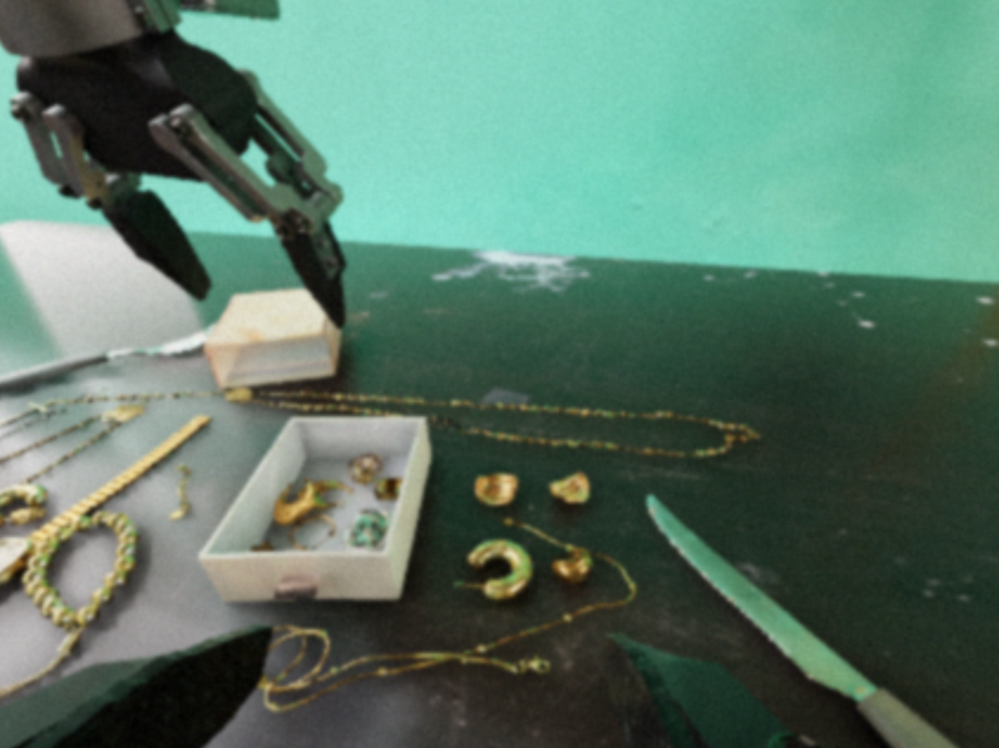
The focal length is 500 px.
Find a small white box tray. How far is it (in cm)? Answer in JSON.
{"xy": [318, 576], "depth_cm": 17.2}
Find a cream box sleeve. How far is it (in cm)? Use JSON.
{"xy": [289, 323], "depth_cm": 31.7}
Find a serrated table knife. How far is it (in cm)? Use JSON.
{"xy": [886, 713], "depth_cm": 14.1}
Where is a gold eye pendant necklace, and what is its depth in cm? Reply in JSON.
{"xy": [121, 410], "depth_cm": 28.6}
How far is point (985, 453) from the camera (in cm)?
25.0
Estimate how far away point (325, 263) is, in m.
0.223
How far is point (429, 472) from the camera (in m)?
0.241
